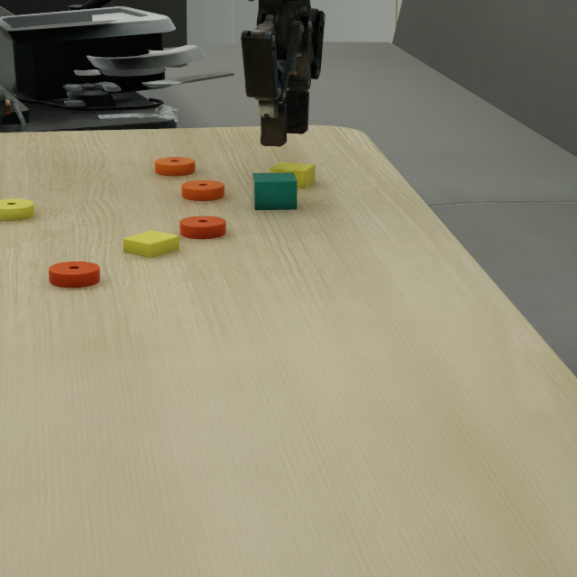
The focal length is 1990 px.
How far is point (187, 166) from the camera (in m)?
1.74
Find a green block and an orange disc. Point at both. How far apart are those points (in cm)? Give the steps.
Green block: pixel (277, 184), depth ≈ 161.3 cm
Orange disc: pixel (201, 225), depth ≈ 152.4 cm
Gap in the image plane ≈ 6.8 cm
Depth gap = 161.3 - 152.4 = 8.9 cm
Straight-line distance = √(gap in the image plane² + depth gap²) = √(6.8² + 8.9²) = 11.2 cm
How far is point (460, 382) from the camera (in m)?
1.19
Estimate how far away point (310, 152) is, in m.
1.84
